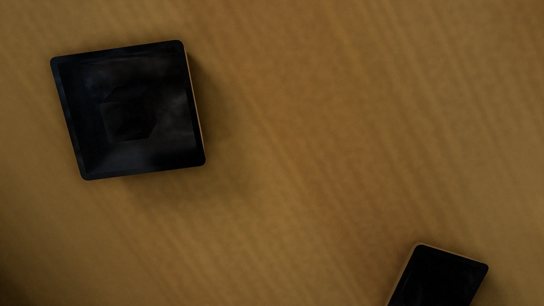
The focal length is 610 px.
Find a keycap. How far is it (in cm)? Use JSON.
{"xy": [120, 102], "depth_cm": 8.0}
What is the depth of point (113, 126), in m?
0.082
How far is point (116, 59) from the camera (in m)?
0.084
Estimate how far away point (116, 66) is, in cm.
8.6
